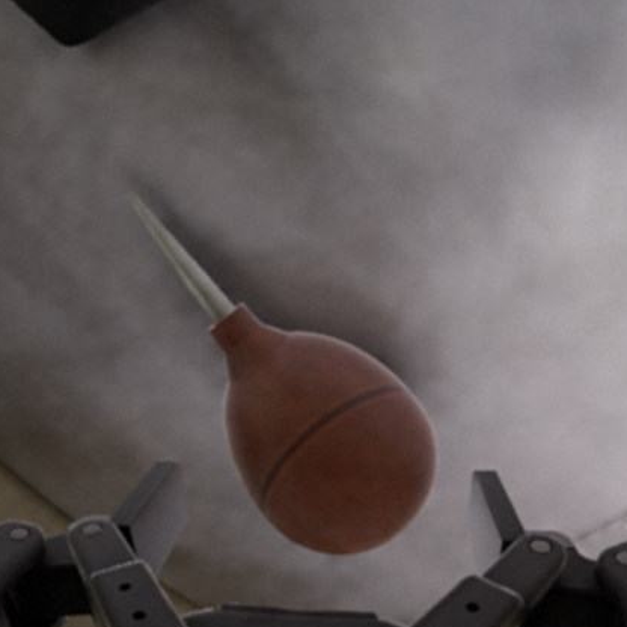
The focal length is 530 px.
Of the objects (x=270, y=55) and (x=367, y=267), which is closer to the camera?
(x=270, y=55)

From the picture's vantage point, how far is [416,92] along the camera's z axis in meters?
0.124

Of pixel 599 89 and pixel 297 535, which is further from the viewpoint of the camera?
pixel 297 535

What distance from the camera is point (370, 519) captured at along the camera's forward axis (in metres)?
0.135

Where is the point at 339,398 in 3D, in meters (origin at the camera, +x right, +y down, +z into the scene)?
(0.007, 0.022, 0.138)

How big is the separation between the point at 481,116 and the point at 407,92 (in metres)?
0.019

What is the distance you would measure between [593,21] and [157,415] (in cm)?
21.0

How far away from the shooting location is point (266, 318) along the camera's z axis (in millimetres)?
176

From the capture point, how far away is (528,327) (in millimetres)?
155

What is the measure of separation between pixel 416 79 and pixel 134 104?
7.8cm

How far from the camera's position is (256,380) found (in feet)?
0.470

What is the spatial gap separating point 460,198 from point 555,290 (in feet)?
0.132

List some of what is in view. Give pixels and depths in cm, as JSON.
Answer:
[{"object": "red rubber blower", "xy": [376, 463], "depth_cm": 13.4}]

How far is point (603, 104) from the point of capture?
0.368ft

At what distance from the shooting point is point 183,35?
0.126 metres

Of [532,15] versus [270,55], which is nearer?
[532,15]

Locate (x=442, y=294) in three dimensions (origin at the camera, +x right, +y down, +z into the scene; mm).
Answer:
(38, -6, 156)

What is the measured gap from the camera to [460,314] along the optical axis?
158 mm
